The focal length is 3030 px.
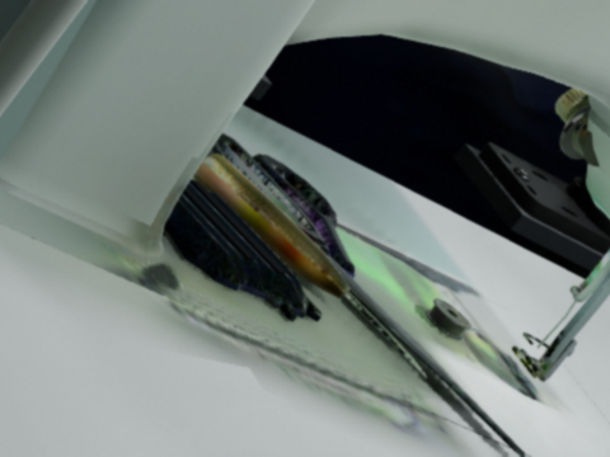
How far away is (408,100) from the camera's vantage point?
2.237 metres

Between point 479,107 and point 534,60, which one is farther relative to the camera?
point 479,107

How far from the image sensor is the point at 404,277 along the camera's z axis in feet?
5.156

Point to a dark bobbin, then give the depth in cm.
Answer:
(442, 319), 152.9 cm

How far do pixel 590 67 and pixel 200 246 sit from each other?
0.204 m

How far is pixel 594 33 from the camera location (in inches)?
54.83

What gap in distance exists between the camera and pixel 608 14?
4.555 feet

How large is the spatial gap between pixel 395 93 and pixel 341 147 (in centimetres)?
6.1

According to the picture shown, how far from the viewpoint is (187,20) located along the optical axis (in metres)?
1.274

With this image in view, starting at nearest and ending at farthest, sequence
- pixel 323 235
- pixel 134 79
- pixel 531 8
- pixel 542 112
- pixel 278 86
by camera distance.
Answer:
1. pixel 134 79
2. pixel 531 8
3. pixel 323 235
4. pixel 278 86
5. pixel 542 112

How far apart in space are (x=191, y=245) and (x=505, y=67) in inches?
41.35

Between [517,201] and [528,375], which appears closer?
[528,375]

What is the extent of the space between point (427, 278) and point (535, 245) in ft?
1.200

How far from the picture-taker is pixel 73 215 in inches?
51.11

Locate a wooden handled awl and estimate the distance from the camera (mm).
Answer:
(253, 211), 1450 mm

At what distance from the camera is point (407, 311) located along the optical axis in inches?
59.93

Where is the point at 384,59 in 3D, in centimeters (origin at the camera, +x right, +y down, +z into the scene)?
(5.8, -12.5, 223.1)

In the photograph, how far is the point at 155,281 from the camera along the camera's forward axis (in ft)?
4.283

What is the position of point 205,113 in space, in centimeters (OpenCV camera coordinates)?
(-4.3, -5.0, 130.6)
